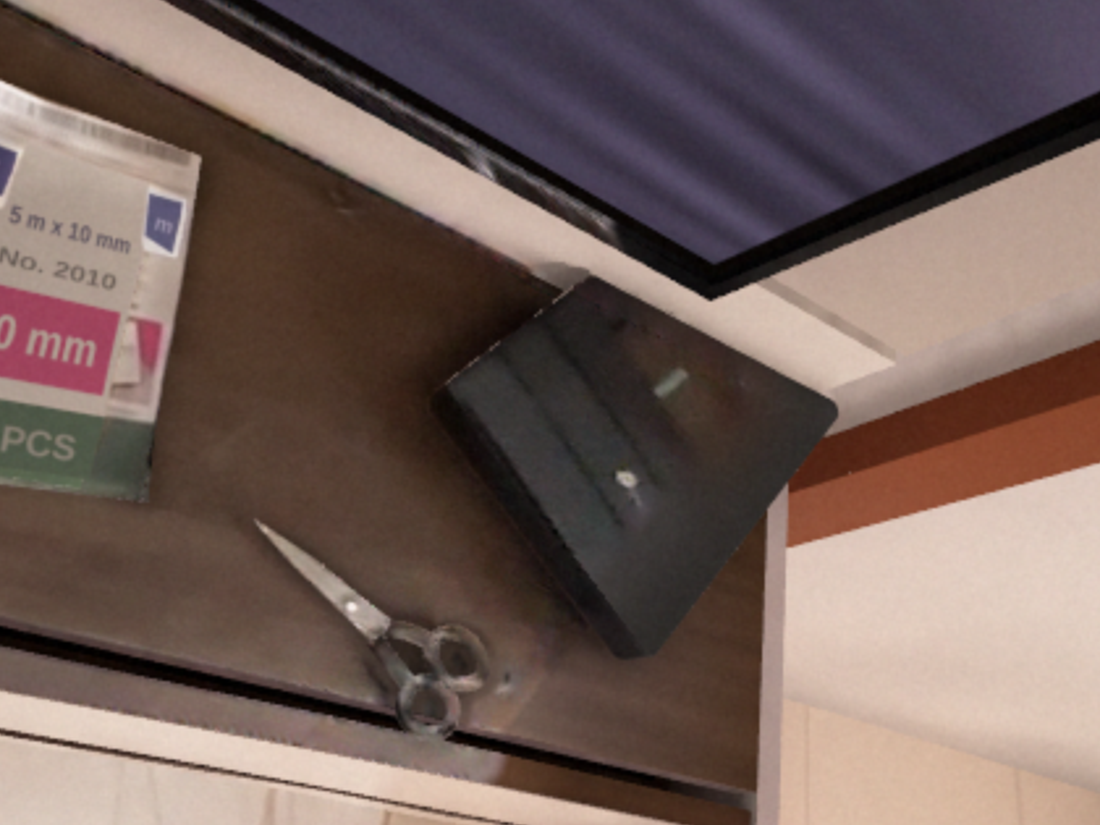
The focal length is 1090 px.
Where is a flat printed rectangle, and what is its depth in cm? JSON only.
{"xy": [77, 386], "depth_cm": 47.7}
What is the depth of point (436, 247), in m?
0.632
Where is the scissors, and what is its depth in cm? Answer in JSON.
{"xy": [441, 679], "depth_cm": 53.4}
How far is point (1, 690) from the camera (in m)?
0.424
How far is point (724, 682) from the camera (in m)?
0.661
